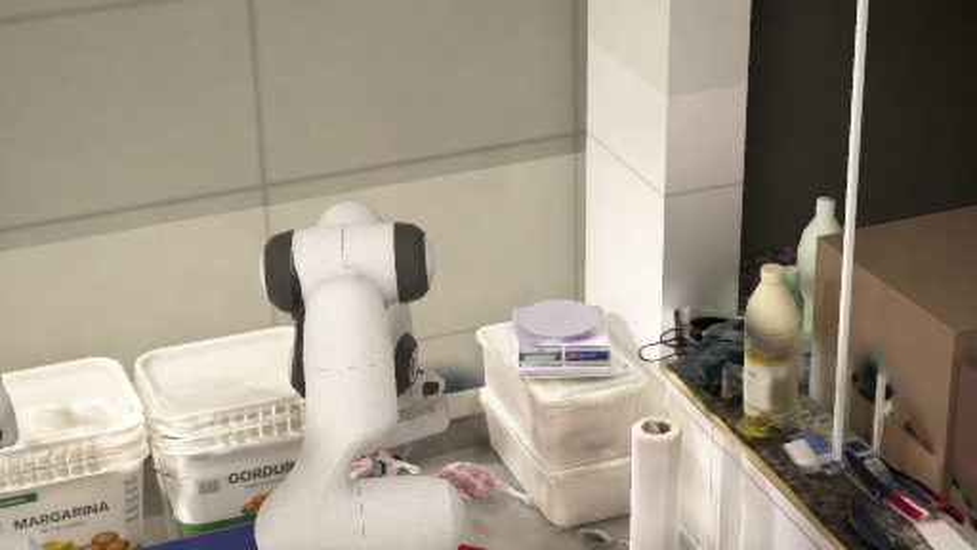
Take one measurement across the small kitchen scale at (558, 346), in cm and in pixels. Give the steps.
Actual size: about 15.6 cm
Opposite edges: (513, 338), (608, 338)
Apparent size = 608 - 513 = 95 px
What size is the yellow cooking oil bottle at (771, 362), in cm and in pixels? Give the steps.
Actual size: about 24.0 cm
Opposite edges: (771, 282), (771, 434)
Apparent size = 434 - 282 = 152 px
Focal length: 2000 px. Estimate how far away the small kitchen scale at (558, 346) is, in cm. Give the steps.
Depth = focal length * actual size / apparent size = 2000 * 15.6 / 95 = 328.4 cm
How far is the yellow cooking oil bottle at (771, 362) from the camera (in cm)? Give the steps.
Depth = focal length * actual size / apparent size = 2000 * 24.0 / 152 = 315.8 cm
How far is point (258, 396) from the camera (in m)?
3.033
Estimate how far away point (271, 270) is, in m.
2.478
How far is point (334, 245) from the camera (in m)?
2.477
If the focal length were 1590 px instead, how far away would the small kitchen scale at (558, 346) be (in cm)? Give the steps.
Depth = focal length * actual size / apparent size = 1590 * 15.6 / 95 = 261.1 cm
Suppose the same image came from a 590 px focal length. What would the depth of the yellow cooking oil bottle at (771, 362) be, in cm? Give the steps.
Depth = focal length * actual size / apparent size = 590 * 24.0 / 152 = 93.2 cm
